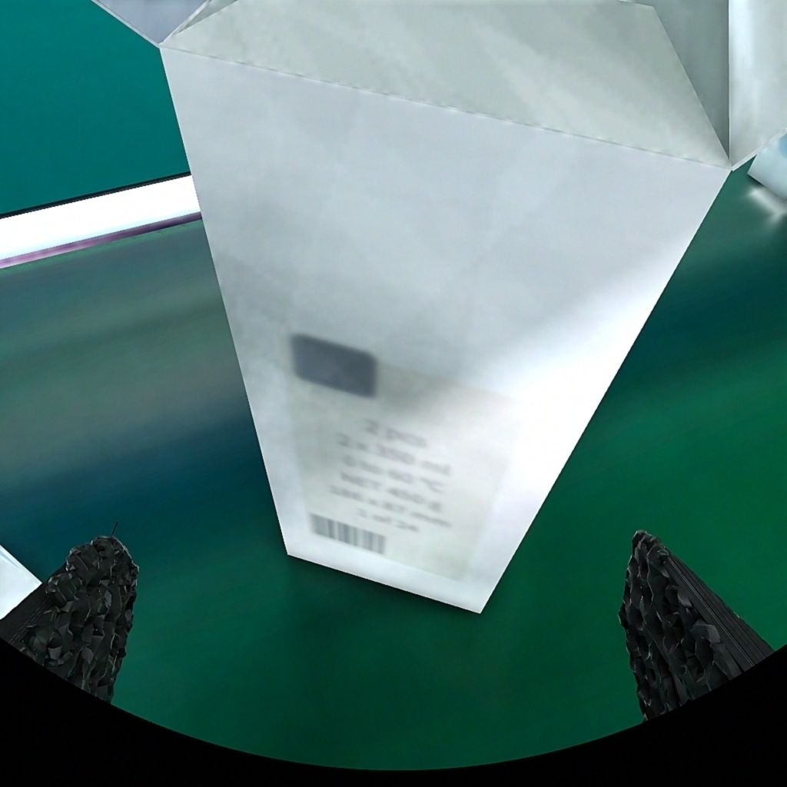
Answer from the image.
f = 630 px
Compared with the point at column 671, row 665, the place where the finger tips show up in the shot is higher.
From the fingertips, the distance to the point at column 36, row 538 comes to 230 mm.
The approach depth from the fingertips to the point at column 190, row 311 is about 233 mm.
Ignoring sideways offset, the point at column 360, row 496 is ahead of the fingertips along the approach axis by 66 mm.
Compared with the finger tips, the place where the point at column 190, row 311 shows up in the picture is higher.
